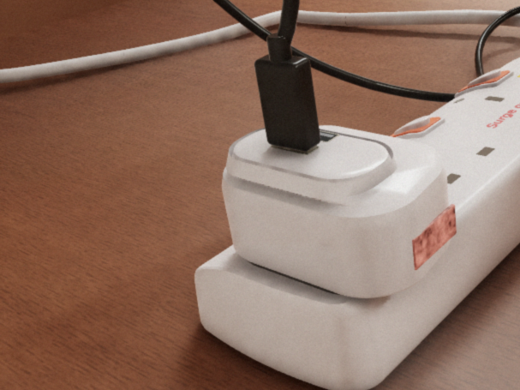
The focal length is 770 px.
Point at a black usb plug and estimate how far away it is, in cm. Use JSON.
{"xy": [276, 70], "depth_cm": 18.9}
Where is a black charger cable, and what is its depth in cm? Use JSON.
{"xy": [288, 3], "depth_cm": 18.3}
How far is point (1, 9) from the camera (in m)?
0.60
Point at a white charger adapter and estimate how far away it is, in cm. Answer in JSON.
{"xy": [326, 217], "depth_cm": 18.3}
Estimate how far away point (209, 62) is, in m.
0.49
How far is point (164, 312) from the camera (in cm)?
24.6
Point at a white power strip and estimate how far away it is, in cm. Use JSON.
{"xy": [488, 155], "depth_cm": 25.4}
